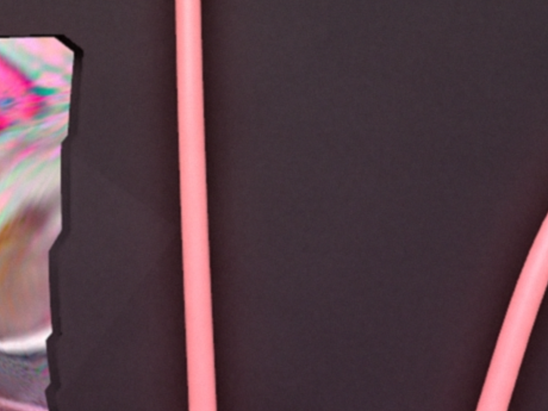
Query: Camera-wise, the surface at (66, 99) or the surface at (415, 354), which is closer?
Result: the surface at (415, 354)
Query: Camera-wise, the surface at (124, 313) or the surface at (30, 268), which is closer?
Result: the surface at (124, 313)
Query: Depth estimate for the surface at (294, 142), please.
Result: ~140 millimetres
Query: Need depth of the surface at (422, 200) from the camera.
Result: ~141 millimetres
